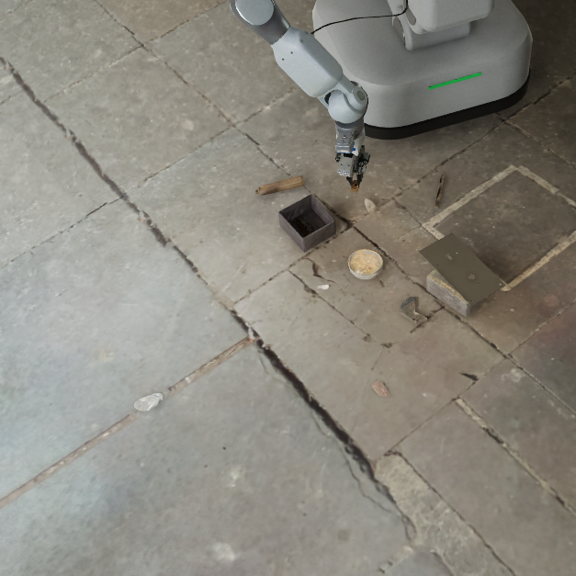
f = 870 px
<question>depth of the flat metal plate located at 448,266
[feet] Just the number.</question>
<answer>7.4</answer>
<question>Need depth of the dark open box located at 318,220 from the camera. [feet] Just the number.</question>
<answer>8.2</answer>
<question>camera to the worn wooden handle located at 281,185 distance pls
[feet] Just the number.</question>
<answer>8.4</answer>
